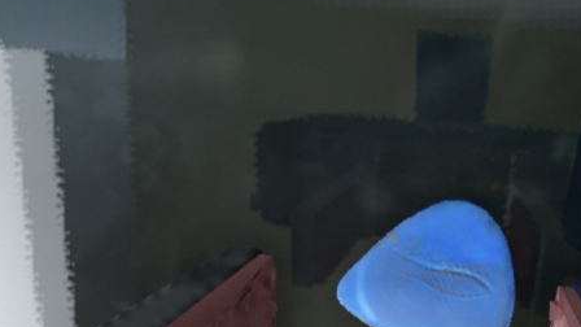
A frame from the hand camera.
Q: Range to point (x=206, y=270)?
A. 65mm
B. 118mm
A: A. 65mm
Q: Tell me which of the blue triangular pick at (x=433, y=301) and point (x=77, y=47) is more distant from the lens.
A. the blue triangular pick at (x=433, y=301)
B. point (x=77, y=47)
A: B. point (x=77, y=47)
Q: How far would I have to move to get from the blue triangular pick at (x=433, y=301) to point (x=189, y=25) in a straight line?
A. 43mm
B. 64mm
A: B. 64mm
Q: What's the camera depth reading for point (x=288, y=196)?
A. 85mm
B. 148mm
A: A. 85mm
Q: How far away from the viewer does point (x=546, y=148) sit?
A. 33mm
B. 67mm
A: B. 67mm
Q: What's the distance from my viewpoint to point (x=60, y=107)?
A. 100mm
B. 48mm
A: A. 100mm
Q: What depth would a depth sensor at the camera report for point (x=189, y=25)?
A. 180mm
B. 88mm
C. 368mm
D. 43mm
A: B. 88mm
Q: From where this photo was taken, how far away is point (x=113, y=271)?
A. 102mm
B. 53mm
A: A. 102mm
